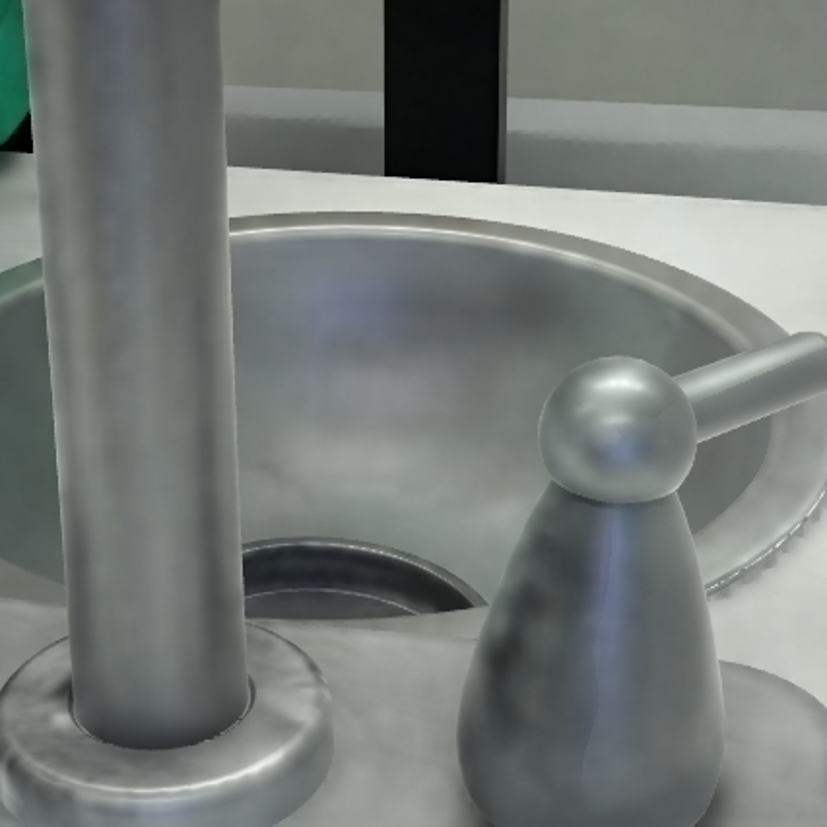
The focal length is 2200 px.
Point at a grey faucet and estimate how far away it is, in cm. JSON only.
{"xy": [138, 268], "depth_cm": 22.1}
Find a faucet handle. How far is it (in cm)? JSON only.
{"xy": [587, 715], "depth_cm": 23.1}
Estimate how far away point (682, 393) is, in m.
0.230
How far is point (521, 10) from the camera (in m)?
1.915
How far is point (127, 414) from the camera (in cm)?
22.7
